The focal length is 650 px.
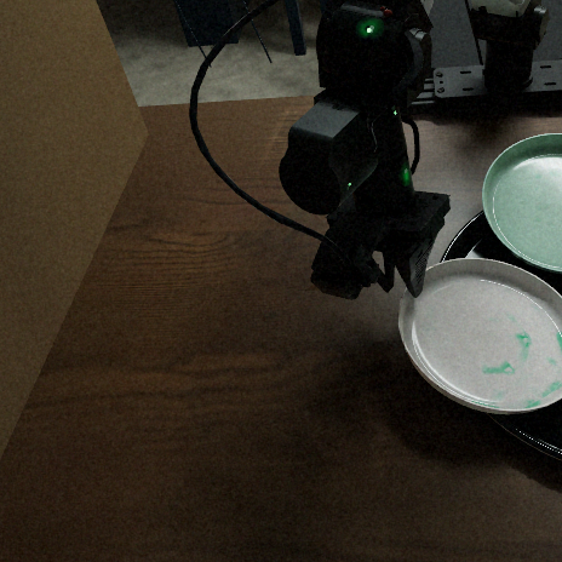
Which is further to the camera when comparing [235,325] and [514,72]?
[514,72]

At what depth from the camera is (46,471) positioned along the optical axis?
66.2 centimetres

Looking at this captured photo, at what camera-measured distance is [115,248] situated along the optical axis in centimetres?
84.0

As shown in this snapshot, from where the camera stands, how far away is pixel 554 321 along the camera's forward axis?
2.124ft

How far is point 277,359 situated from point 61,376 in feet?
0.771

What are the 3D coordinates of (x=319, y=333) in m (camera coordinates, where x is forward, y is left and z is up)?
(0.701, -0.042, -0.056)

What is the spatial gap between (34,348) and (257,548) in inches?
12.85

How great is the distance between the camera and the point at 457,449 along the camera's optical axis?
1.938 ft

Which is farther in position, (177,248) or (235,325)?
(177,248)

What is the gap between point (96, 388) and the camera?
0.713 m

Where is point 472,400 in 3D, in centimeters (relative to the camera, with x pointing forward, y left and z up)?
(58.5, -17.5, -10.9)

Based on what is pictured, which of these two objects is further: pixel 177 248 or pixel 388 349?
pixel 177 248

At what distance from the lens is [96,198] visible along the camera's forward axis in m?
0.840

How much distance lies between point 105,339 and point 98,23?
39.3cm

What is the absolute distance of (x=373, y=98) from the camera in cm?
50.4

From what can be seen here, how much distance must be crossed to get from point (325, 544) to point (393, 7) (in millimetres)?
439

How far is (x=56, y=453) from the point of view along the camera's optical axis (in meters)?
0.673
